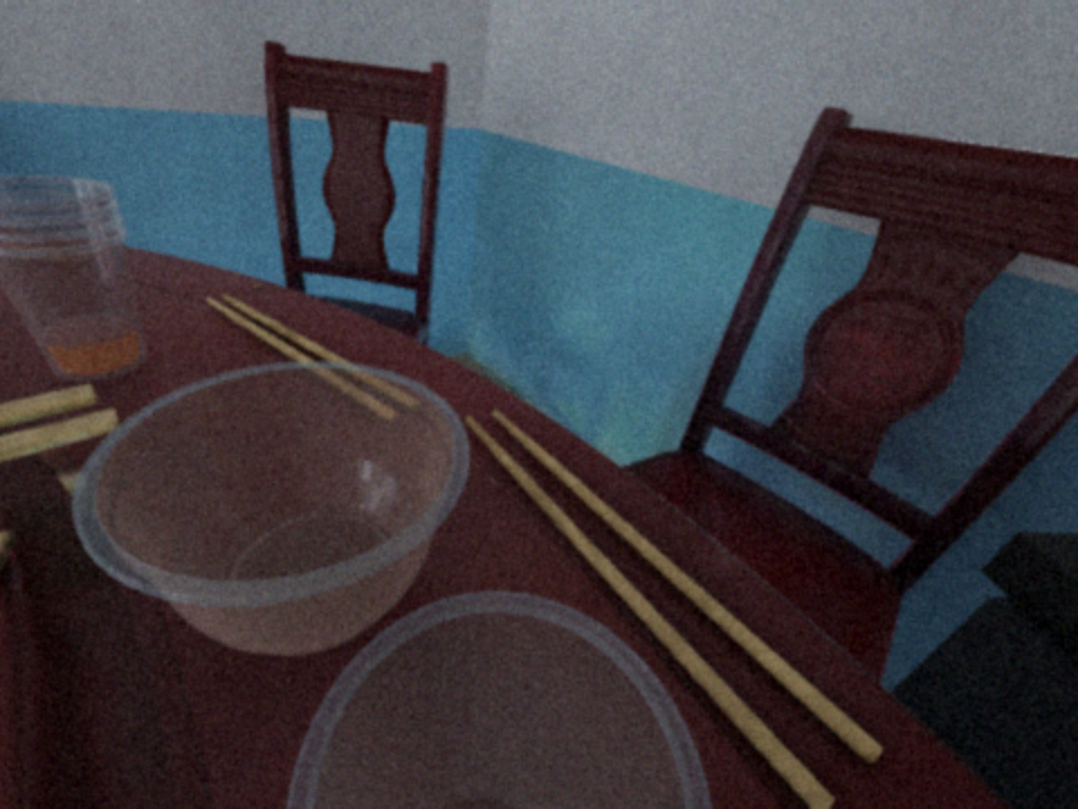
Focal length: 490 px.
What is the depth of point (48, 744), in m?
0.147
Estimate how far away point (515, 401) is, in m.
0.330
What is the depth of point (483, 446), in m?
0.286
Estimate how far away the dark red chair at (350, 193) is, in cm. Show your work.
True size ≈ 38.8 cm
Edges: (274, 187), (437, 200)
Size in pixels = sqrt((437 - 274)^2 + (200 - 187)^2) = 164 px
Distance = focal length * true size / size in pixels = 490 * 38.8 / 164 = 115.9 cm
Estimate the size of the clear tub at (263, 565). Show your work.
True size ≈ 11.3 cm
Edges: (145, 405), (417, 574)
Size in pixels = sqrt((417 - 145)^2 + (574 - 405)^2) = 320 px
